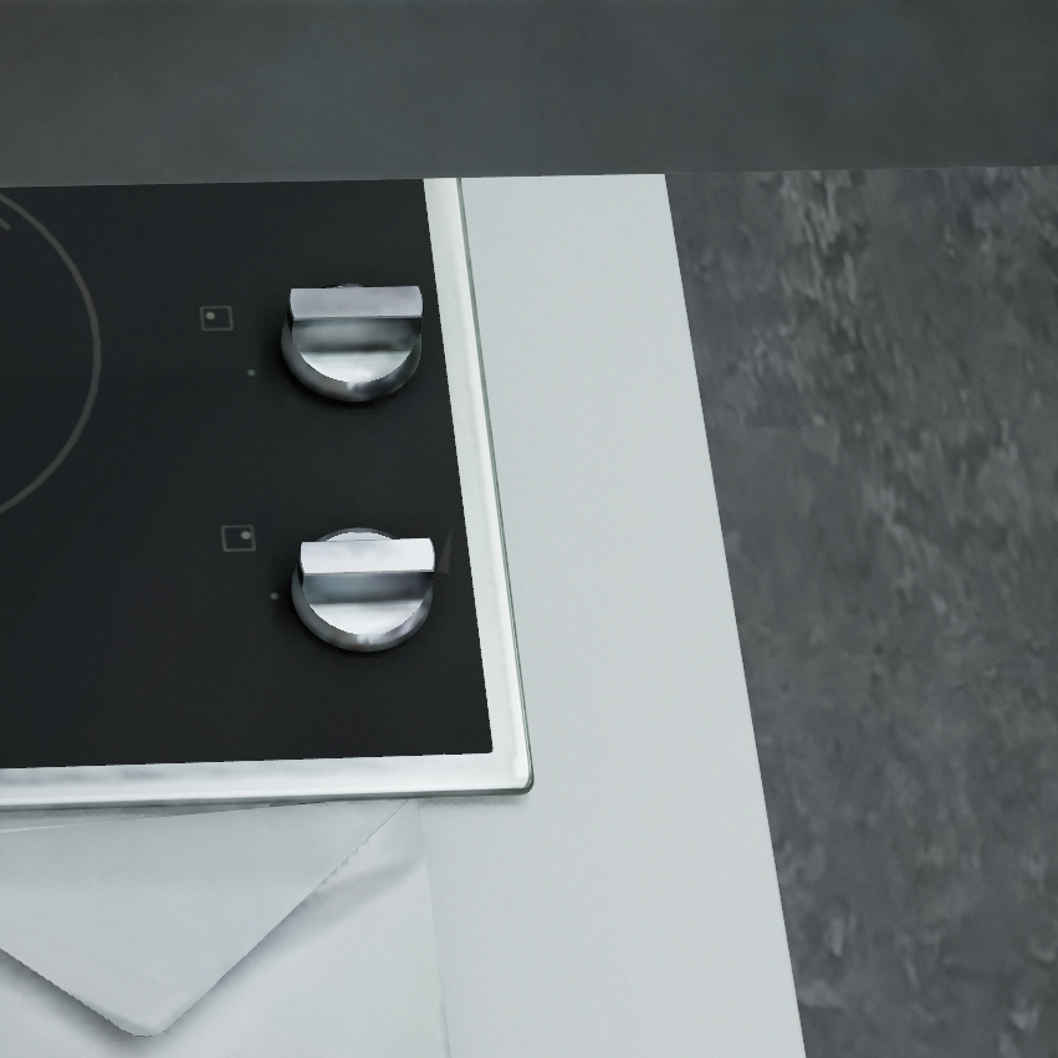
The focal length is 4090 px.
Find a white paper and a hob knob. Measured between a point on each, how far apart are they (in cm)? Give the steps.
White paper: at (59, 1018), depth: about 111.8 cm
Hob knob: at (354, 586), depth: about 117.6 cm
Difference across the image: about 14.3 cm
Depth difference = 117.6 - 111.8 = 5.8 cm
Straight-line distance = sqrt(difference across the image^2 + depth difference^2) = sqrt(14.3^2 + 5.8^2) = 15.4 cm
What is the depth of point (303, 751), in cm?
116.4
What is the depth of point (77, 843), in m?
1.145
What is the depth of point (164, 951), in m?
1.123
